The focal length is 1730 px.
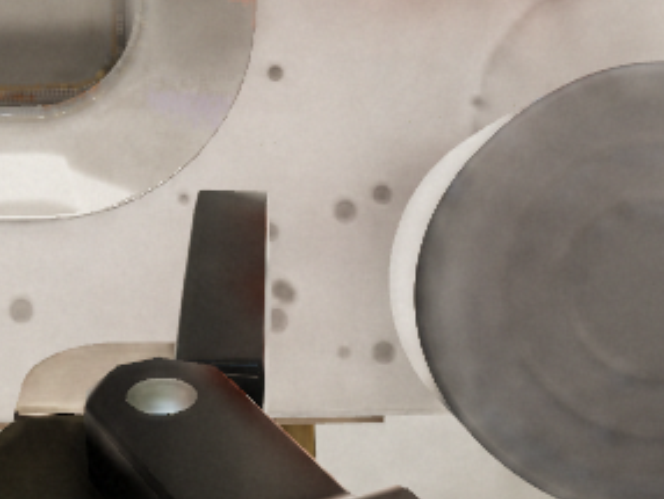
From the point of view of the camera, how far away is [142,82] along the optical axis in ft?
0.73

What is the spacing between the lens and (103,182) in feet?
0.73

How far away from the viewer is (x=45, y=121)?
22.2 centimetres

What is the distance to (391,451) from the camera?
2.576 feet

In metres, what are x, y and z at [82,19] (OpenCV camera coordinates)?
(-0.042, -0.039, 0.291)

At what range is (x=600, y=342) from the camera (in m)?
0.16

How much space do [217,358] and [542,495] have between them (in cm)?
67.3

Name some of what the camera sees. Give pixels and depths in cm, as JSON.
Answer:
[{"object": "grey cylinder", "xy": [530, 284], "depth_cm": 16.4}]

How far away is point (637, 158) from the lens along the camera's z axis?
0.16 meters

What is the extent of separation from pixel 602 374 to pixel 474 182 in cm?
2.1

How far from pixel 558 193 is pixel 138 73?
0.251 feet

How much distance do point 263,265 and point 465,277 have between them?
1.07 inches

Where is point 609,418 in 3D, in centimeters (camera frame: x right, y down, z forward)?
(2.5, 1.6, 16.4)

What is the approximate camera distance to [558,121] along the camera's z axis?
16.4 centimetres

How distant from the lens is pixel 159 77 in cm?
22.3
